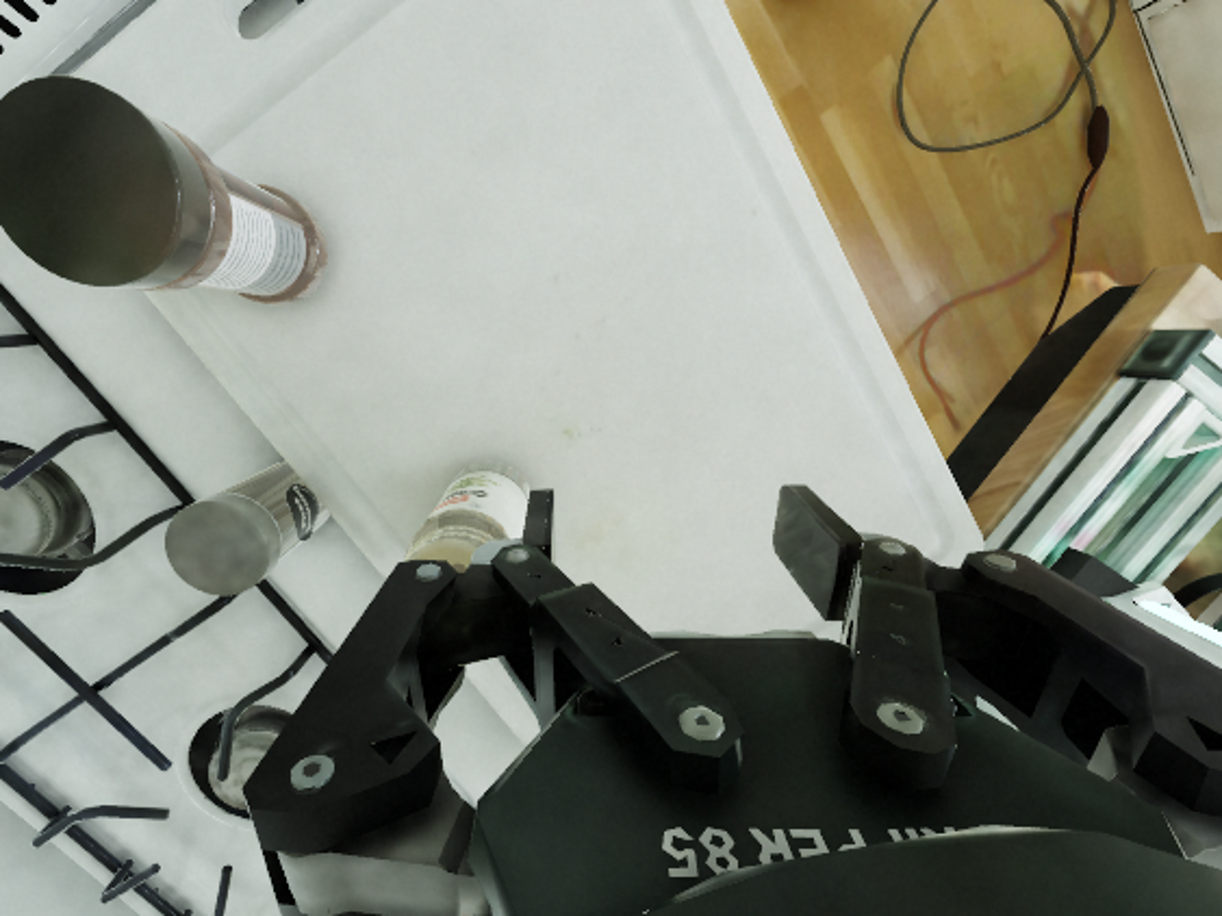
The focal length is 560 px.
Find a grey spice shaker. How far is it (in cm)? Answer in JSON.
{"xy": [259, 487], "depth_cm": 26.6}
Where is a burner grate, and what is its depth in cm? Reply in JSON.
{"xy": [18, 628], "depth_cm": 31.5}
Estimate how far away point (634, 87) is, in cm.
24.7
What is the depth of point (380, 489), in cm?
29.0
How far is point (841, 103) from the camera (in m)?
1.111
